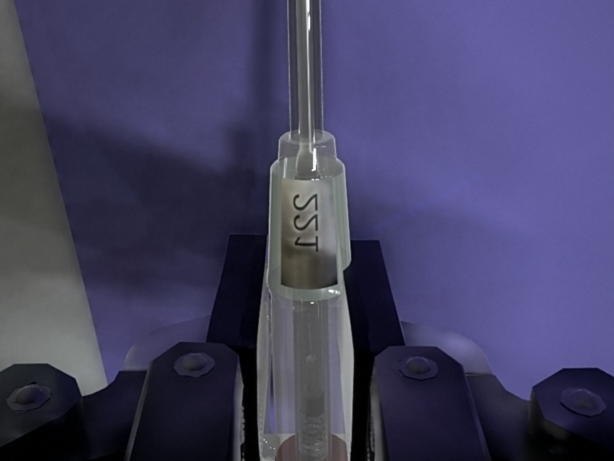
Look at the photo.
distance from camera to the spot at pixel x=372, y=285?
11.7 cm
Estimate how far the spot at pixel x=98, y=449 lies from the spot at pixel x=374, y=148 in the physical scene.
7.2 cm
Where along the depth axis is the spot at pixel x=74, y=389, counting from the camera?
8.7 cm
From the spot at pixel x=68, y=225, how far is the spot at pixel x=12, y=133?
2.2 cm
Estimate how far from the lens the spot at pixel x=374, y=148 is.
13.4 cm
How far from the camera would you say the spot at pixel x=68, y=225 is?
14.5 cm
